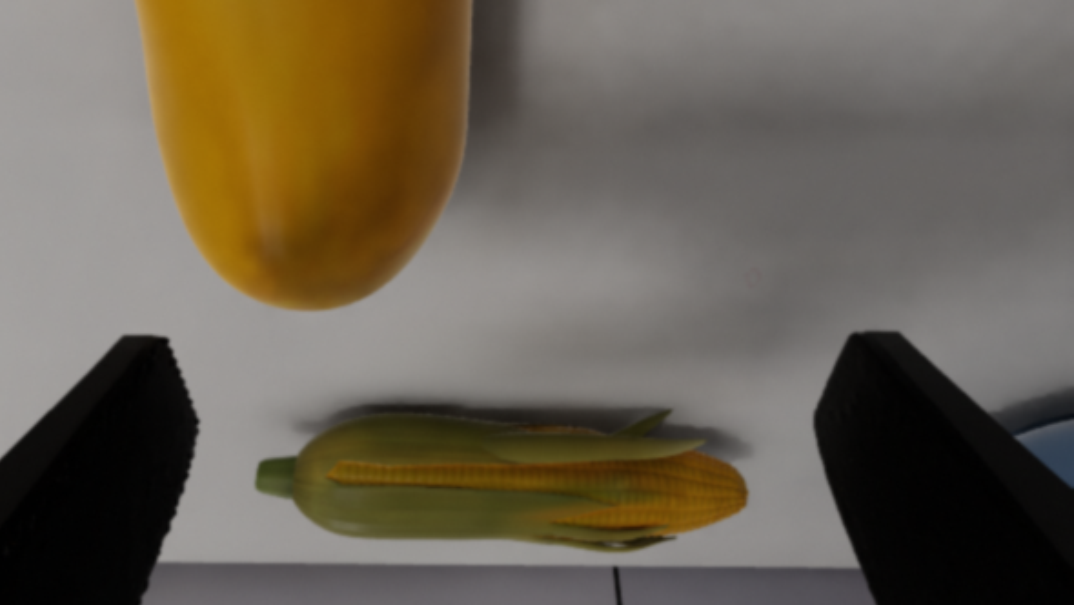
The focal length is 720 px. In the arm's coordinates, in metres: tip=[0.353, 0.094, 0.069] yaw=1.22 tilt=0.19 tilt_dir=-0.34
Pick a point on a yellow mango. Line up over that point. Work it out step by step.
Yellow mango: pixel (319, 132)
Where the gripper would land: (499, 41)
Offset right in the image ≈ -0.028 m
Offset up in the image ≈ 0.023 m (measured in the arm's xy plane; from this camera angle, the point appears below the landing spot)
Image right, in the arm's axes = (cos(yaw), sin(yaw)) = (cos(1.22), sin(1.22)) = (0.344, 0.939)
Image up, in the arm's axes = (-sin(yaw), cos(yaw)) = (-0.939, 0.344)
Move = offset right × image right + offset up × image up = -0.028 × (0.344, 0.939) + 0.023 × (-0.939, 0.344) = (-0.031, -0.018) m
Target = tip + move = (0.353, 0.094) + (-0.031, -0.018) = (0.322, 0.076) m
Distance to move = √((-0.031)² + (-0.018)²) = 0.036 m
Already lined up (within 0.02 m)? 0.036 ≥ 0.02, so no
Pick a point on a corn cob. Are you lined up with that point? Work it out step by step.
Corn cob: pixel (406, 471)
Where the gripper would land: (499, 41)
Offset right in the image ≈ -0.034 m
Offset up in the image ≈ -0.170 m
Image right, in the arm's axes = (cos(yaw), sin(yaw)) = (cos(1.22), sin(1.22)) = (0.344, 0.939)
Image up, in the arm's axes = (-sin(yaw), cos(yaw)) = (-0.939, 0.344)
Move = offset right × image right + offset up × image up = -0.034 × (0.344, 0.939) + (-0.170) × (-0.939, 0.344) = (0.148, -0.090) m
Target = tip + move = (0.353, 0.094) + (0.148, -0.090) = (0.501, 0.004) m
Distance to move = √(0.148² + (-0.090)²) = 0.173 m
Lined up (within 0.02 m)? 0.173 ≥ 0.02, so no
